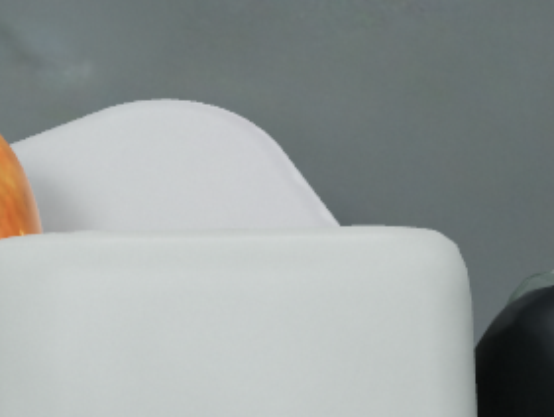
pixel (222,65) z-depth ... 45.3 cm
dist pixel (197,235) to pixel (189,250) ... 0.2 cm
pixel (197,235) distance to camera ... 11.2 cm
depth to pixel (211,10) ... 47.4 cm
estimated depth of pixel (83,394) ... 10.7 cm
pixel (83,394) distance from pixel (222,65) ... 35.3 cm
